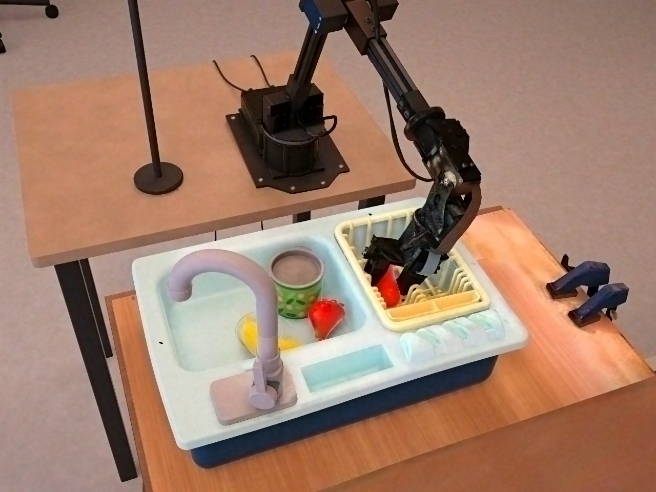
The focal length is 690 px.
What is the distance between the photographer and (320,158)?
3.716ft

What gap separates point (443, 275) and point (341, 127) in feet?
1.529

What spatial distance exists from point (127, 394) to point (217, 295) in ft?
0.511

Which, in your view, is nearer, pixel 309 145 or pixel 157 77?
pixel 309 145

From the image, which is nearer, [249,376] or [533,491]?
[533,491]

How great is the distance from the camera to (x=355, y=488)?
0.590 m

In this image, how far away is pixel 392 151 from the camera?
1.167 m

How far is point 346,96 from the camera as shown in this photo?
129.3 centimetres

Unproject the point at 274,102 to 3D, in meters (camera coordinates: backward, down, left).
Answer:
(-1.017, -0.212, 0.079)

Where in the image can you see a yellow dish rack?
(439, 303)

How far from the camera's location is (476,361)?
74.0 cm

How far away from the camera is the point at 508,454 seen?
2.038 ft

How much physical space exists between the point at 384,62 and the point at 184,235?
0.415 metres

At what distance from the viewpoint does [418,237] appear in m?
0.735

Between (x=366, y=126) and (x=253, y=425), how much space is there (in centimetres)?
70.2

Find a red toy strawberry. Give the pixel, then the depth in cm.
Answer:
(328,309), 77.8 cm

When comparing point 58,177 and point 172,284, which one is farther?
point 58,177

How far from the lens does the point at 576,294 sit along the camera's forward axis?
2.957 feet

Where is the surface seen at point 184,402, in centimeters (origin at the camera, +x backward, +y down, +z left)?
(-66.0, 15.0, 13.8)

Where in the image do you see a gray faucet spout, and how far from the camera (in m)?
(241,266), 0.547 m
